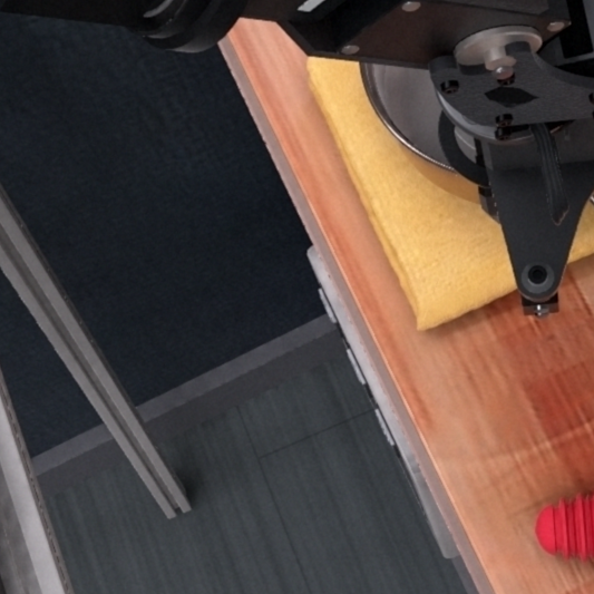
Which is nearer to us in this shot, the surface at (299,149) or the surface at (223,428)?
The surface at (299,149).
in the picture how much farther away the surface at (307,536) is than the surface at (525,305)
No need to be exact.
0.9 metres.
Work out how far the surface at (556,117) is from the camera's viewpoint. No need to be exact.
0.4 metres.
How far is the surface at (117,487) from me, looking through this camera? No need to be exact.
1.4 metres.
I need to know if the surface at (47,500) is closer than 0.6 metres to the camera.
No.
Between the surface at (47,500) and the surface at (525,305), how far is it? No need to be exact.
1.0 metres.
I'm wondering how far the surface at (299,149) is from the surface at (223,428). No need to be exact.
0.8 metres.
